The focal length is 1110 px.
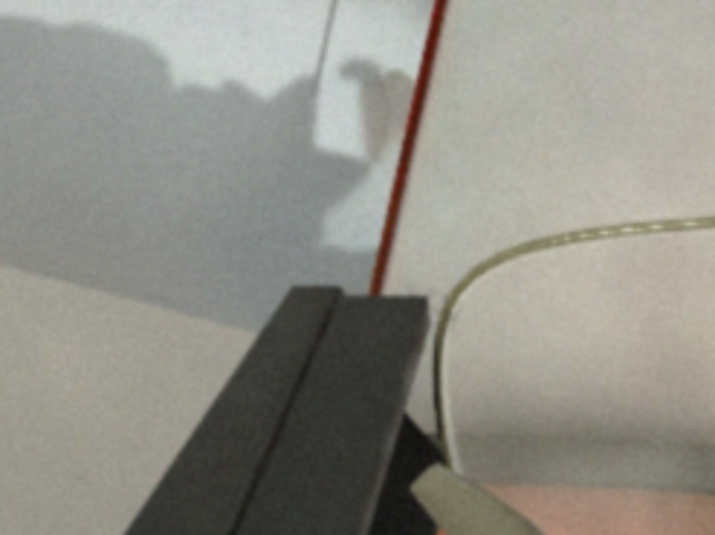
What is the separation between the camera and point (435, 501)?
6.5 cm

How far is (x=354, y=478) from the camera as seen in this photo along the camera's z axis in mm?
81

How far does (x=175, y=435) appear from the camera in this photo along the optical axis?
65.30 inches

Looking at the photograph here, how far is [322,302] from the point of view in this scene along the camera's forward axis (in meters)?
0.099

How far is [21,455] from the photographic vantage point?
1.726 m

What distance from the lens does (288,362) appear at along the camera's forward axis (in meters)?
0.092

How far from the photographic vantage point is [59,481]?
173.2 cm
